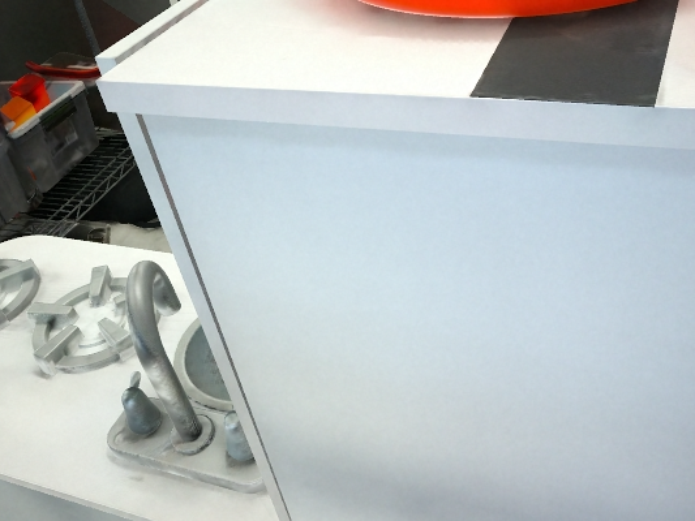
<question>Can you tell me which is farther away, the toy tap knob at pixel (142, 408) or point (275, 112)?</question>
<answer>The toy tap knob at pixel (142, 408) sits farther back.</answer>
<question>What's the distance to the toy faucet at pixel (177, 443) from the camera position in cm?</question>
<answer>Estimated at 54.6 centimetres.</answer>
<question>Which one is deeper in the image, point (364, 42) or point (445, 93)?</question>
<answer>It would be point (364, 42).</answer>
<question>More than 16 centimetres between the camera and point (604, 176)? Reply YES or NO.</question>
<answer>YES</answer>
